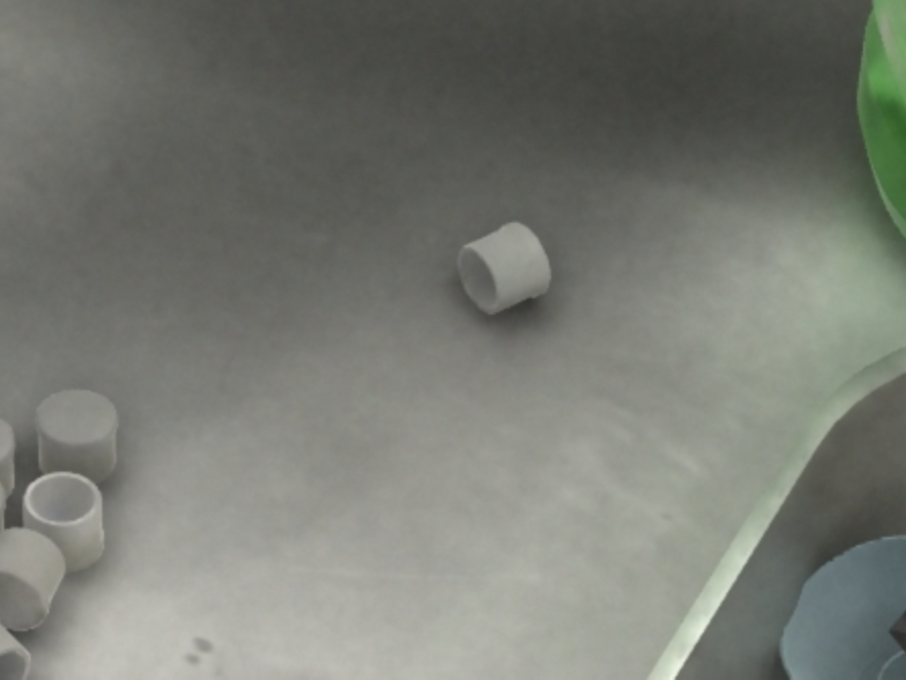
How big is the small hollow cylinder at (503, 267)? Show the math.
True size ≈ 1.9 cm
Edges: (487, 236), (520, 300)
Size in pixels = √((520 − 487)² + (300 − 236)²) = 72 px
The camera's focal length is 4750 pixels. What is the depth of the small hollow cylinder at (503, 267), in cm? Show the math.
Distance from the camera = focal length × true size / size in pixels = 4750 × 1.9 / 72 = 125.3 cm
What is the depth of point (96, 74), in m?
1.33
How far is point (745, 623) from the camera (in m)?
1.21
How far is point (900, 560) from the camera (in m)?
1.25
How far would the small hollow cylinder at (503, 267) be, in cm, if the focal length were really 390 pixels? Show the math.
Distance from the camera = focal length × true size / size in pixels = 390 × 1.9 / 72 = 10.3 cm
